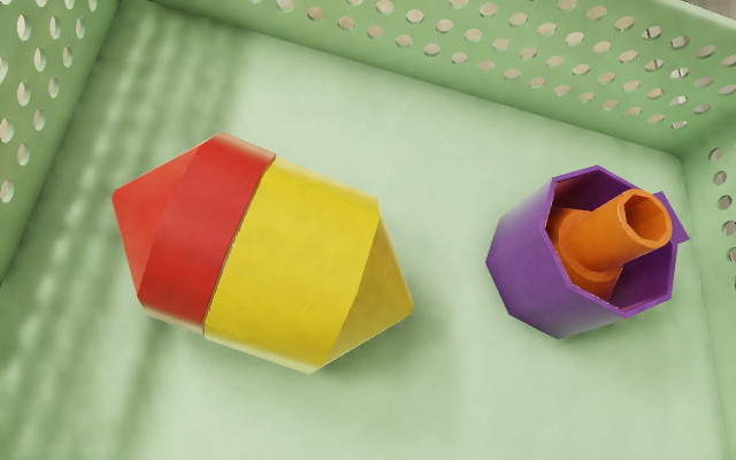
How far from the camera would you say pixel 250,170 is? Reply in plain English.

Approximately 157 mm.

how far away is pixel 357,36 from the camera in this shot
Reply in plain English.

Looks like 251 mm.

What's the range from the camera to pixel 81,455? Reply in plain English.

Estimated at 172 mm.

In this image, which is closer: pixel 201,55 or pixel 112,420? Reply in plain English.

Pixel 112,420, it seems.

